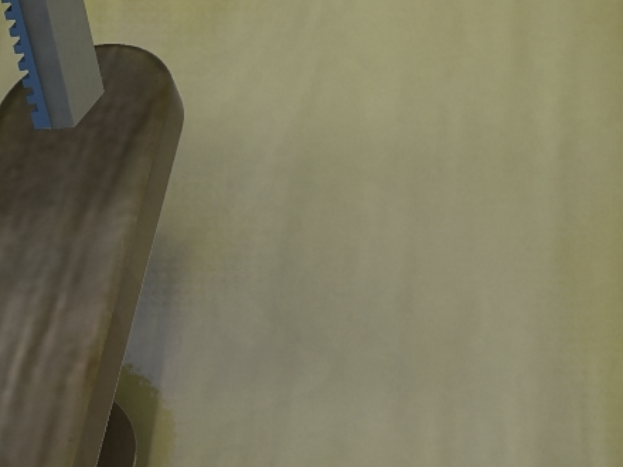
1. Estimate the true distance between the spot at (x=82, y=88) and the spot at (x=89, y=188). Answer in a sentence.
In the real scene, the spot at (x=82, y=88) and the spot at (x=89, y=188) are separated by 8.5 cm, point to point.
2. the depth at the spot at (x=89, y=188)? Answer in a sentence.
Measured from the camera, the spot at (x=89, y=188) is 78.6 cm away.
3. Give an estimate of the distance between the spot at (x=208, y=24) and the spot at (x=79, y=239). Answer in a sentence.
The real-world distance between the spot at (x=208, y=24) and the spot at (x=79, y=239) is approximately 18.1 cm.
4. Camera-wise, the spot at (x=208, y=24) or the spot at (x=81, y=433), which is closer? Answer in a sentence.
Measured from the camera, the closer of the spot at (x=208, y=24) and the spot at (x=81, y=433) is the spot at (x=81, y=433).
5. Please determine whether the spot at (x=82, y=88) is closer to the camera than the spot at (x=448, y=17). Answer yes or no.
yes
